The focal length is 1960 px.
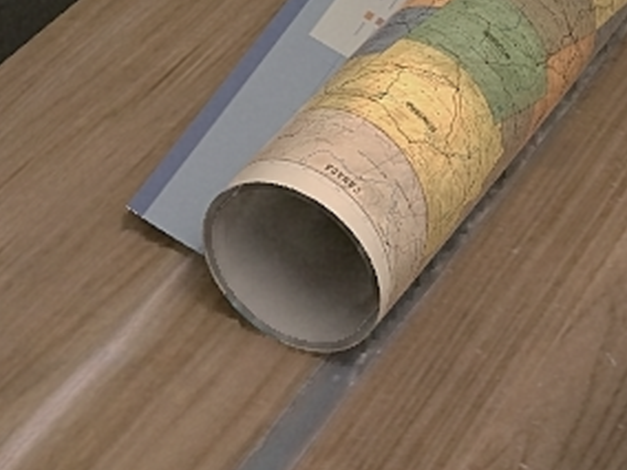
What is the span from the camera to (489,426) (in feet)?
2.871

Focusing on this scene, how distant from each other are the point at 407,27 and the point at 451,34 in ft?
0.073

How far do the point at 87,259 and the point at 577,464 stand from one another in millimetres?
257

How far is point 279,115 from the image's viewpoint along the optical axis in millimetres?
1021

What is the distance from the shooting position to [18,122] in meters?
1.023

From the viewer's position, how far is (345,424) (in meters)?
0.871

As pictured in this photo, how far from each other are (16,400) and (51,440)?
29mm

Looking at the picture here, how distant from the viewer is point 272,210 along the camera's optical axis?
0.936 meters

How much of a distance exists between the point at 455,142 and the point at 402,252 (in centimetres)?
6.8

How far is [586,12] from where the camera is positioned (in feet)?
3.305

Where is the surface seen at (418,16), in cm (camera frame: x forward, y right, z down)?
(95.6, 5.1, -10.7)

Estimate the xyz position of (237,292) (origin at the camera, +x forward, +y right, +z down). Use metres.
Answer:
(0.908, -0.035, 0.027)

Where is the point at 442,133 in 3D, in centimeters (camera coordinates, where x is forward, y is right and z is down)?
(90.1, 5.9, -4.7)

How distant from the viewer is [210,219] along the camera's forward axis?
0.893 m

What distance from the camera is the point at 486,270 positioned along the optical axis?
0.955 metres

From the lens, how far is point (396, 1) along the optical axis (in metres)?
1.108
